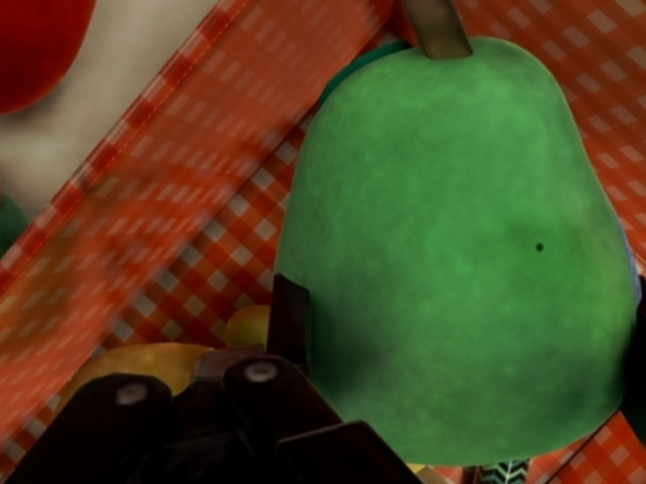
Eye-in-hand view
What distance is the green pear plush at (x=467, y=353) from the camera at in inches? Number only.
5.7
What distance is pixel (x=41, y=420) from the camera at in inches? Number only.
10.0
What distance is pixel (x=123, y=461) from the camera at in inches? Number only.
4.0
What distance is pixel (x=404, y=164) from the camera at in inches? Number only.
5.7
